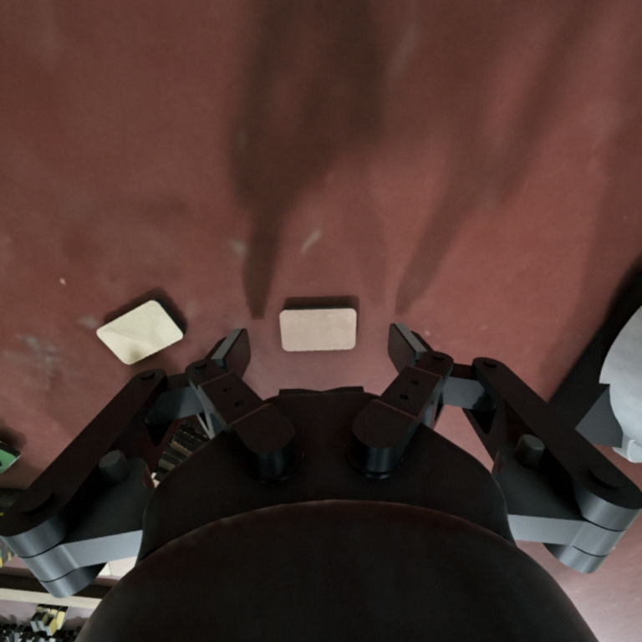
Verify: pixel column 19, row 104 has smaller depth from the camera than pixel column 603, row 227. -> yes
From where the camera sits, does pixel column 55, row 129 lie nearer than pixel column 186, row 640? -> no
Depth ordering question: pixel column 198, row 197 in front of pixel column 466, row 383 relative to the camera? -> no
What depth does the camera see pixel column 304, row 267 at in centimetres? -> 14.5 cm
